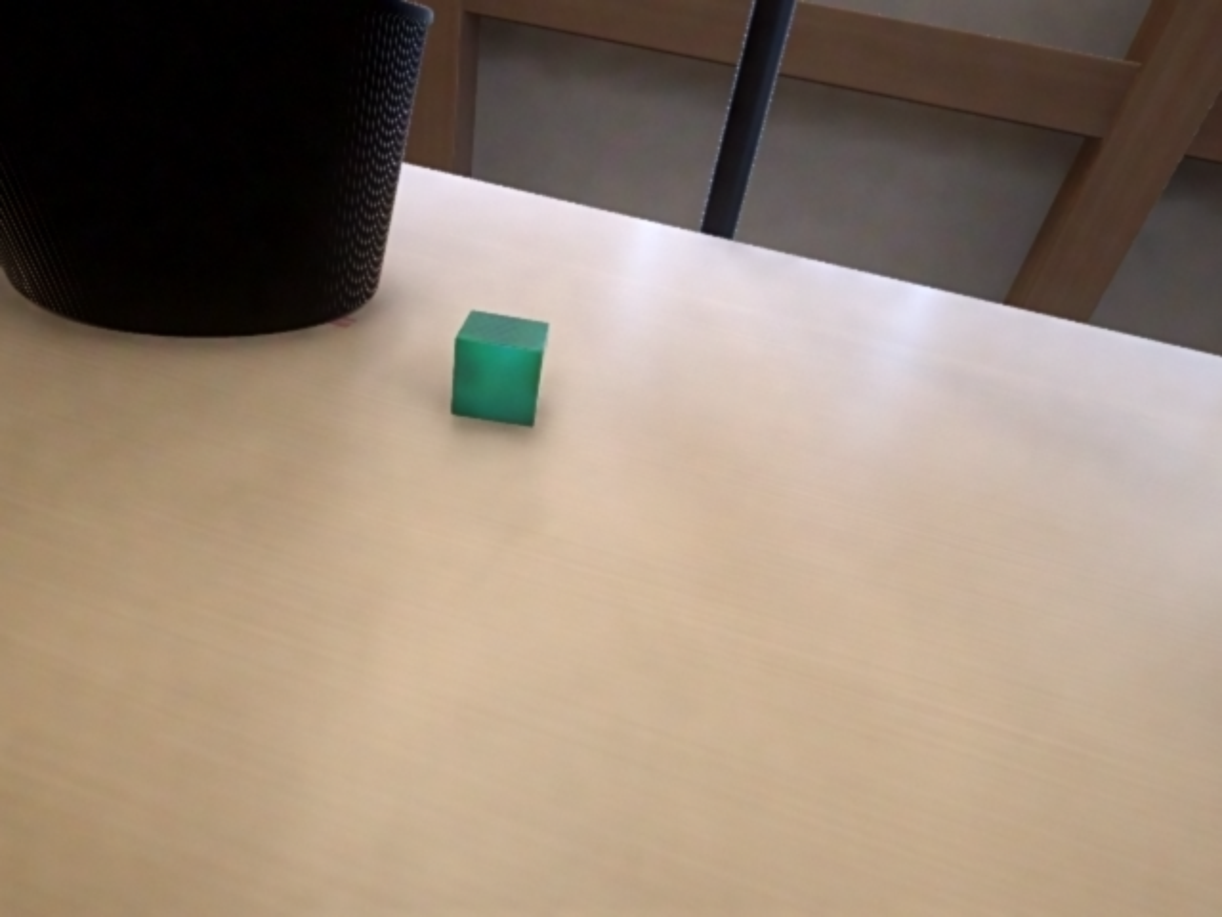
<question>Estimate the camera's range to the green cube.</question>
<answer>About 15 centimetres</answer>
<question>Is the green cube small enough across to fit a 1 centimetre opening?</question>
<answer>Nope</answer>
